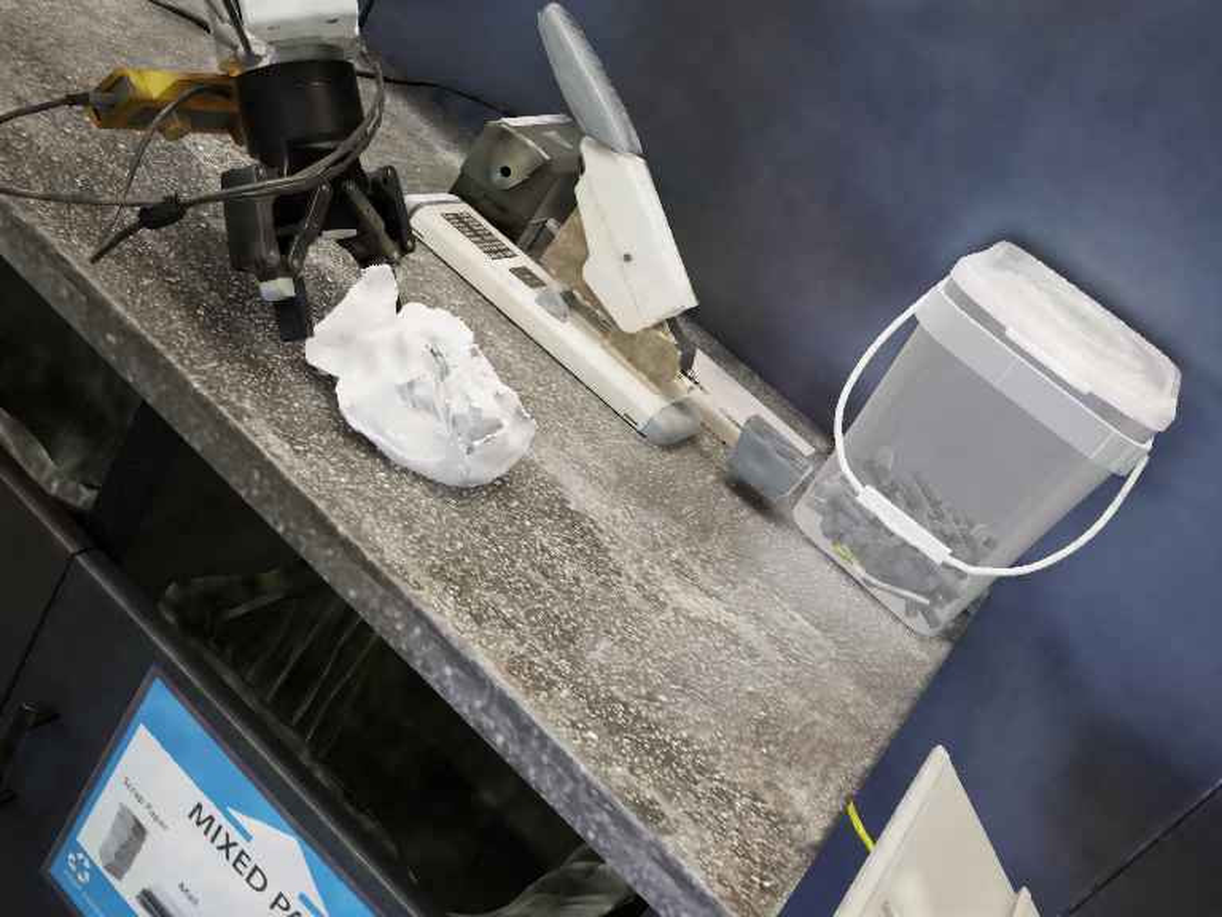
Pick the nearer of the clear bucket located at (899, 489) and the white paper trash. The white paper trash.
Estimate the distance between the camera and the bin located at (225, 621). 92.2 cm.
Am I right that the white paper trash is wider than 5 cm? Yes.
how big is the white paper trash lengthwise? 14.9 cm.
